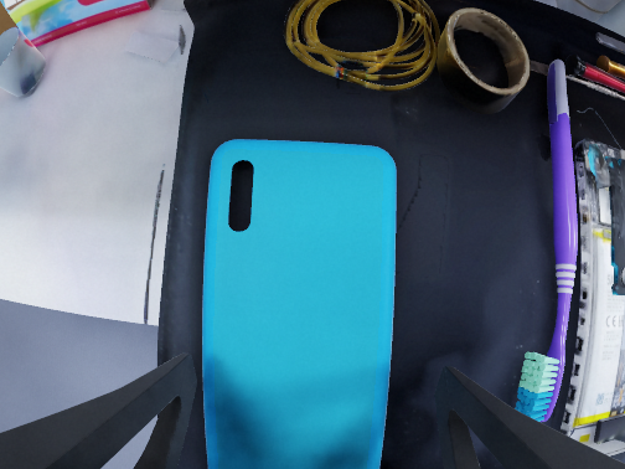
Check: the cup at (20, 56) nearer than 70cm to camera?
Yes
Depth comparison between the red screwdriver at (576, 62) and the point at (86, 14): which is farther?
The point at (86, 14)
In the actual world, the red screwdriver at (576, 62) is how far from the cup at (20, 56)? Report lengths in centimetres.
52.8cm
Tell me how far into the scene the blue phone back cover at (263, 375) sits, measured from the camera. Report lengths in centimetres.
11.5cm
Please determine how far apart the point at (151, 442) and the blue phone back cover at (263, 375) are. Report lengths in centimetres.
4.6cm
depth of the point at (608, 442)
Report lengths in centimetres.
10.3cm
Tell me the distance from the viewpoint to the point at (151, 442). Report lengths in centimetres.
8.2cm
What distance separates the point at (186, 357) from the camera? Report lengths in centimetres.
9.9cm
